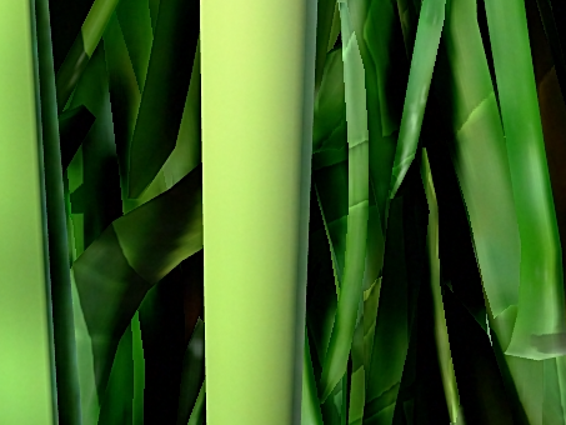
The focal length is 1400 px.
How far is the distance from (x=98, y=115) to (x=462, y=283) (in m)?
0.057

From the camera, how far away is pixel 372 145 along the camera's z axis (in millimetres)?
177

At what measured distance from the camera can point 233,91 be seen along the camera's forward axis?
0.078 m

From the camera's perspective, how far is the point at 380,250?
19.1 centimetres

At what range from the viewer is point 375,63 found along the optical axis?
17.1 centimetres

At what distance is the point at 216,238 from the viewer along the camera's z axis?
0.272 feet

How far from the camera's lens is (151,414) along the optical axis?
0.205 meters

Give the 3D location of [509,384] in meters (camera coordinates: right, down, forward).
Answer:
(0.031, 0.024, 0.195)

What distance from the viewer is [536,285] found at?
5.65 inches

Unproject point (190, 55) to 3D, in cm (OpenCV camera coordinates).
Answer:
(-0.9, -1.6, 14.2)

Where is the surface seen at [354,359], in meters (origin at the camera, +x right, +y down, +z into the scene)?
(0.010, 0.020, 0.197)

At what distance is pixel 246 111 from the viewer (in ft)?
0.257

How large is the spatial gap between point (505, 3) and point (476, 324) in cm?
7.1

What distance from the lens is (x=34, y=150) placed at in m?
0.143
